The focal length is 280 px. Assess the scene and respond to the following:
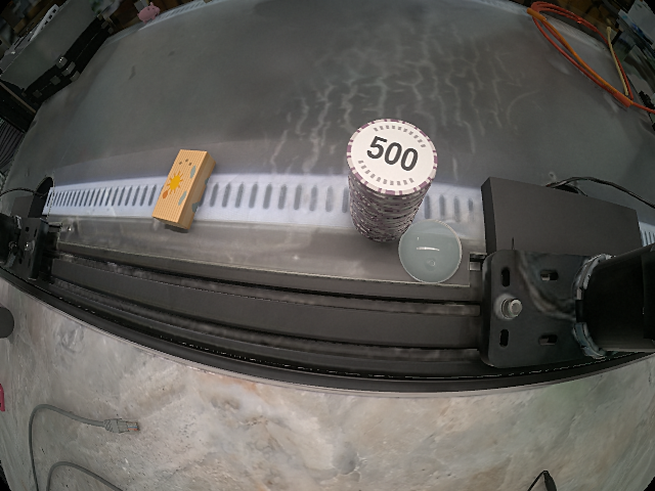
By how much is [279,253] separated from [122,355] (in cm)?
16.4

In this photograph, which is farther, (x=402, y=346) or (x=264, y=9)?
(x=264, y=9)

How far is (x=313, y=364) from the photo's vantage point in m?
0.16

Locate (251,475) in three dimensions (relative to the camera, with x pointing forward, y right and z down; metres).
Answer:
(0.142, -0.054, 0.162)

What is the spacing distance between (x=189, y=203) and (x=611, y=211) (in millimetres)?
341

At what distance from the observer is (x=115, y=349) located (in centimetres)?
17.4

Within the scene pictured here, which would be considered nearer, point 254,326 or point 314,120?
point 254,326

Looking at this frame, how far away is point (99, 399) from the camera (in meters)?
0.16

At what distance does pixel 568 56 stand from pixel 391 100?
0.30 m

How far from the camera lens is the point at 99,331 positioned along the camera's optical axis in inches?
7.12

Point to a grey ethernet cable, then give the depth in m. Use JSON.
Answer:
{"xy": [125, 423], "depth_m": 0.149}

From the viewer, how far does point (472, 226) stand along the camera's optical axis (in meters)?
0.17

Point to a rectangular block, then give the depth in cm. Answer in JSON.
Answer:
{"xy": [179, 198], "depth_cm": 17.7}

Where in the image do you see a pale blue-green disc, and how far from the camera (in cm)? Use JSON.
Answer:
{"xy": [428, 244], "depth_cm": 15.5}

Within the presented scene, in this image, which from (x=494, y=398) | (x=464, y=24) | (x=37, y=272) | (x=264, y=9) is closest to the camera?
(x=494, y=398)

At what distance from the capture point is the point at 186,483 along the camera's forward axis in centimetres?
14.1

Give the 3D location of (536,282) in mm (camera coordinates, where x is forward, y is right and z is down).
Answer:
(130, 124, 22)

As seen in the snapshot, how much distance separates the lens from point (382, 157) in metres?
0.11

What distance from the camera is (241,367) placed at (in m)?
0.18

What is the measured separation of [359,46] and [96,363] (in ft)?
1.29
